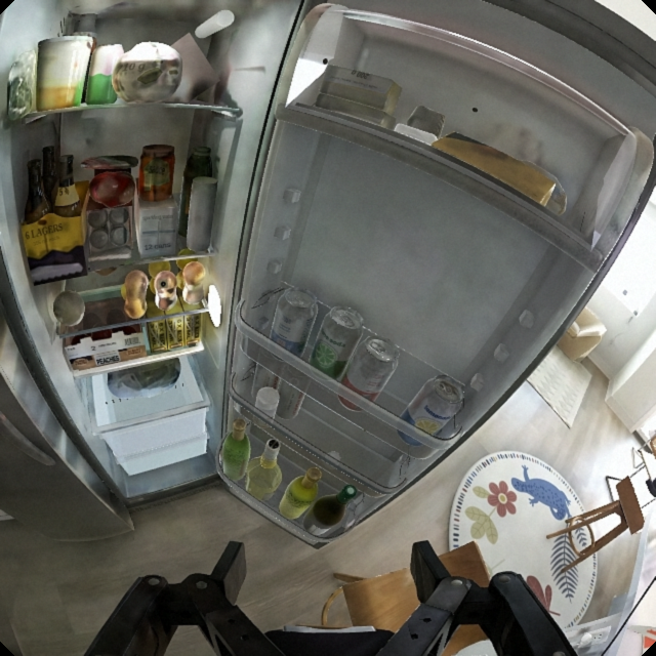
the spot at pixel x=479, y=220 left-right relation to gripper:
Right.
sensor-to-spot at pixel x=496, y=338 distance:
42.0 centimeters.
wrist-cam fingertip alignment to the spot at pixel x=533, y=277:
Right 27.8 centimeters; up 21.3 centimeters.
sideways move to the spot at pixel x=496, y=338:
Right 25.1 centimeters.
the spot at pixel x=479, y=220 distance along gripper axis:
18.7 centimeters.
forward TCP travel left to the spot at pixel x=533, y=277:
19.1 centimeters.
